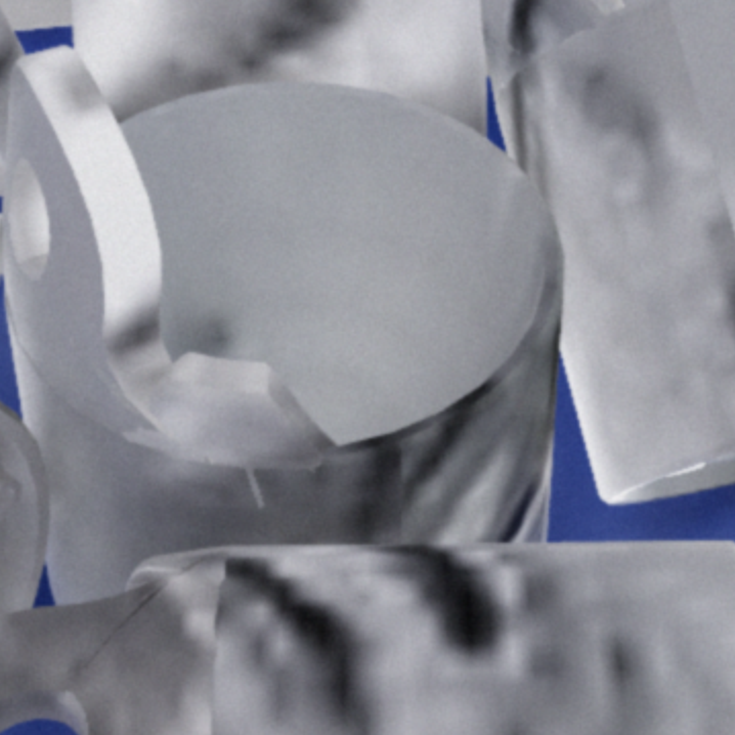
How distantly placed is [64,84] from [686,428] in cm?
12.0

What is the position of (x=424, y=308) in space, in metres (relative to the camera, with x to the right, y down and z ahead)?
(0.011, -0.011, 0.454)

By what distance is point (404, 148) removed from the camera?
445 millimetres

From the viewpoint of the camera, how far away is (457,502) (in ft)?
1.310

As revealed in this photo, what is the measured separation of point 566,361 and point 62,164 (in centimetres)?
11.5

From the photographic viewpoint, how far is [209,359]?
0.374 metres

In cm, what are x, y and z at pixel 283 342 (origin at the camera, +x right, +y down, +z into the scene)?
(-1.6, -0.5, 46.2)

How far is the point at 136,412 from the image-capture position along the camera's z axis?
37.8 cm

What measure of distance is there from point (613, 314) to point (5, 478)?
0.358 feet

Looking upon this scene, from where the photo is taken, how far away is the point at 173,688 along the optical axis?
0.327 m

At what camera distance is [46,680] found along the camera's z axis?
332 millimetres

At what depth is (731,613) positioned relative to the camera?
335mm

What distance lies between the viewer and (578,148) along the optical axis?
16.29 inches

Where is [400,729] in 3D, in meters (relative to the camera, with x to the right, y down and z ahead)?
(0.004, 0.049, 0.322)

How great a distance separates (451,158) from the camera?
0.439m
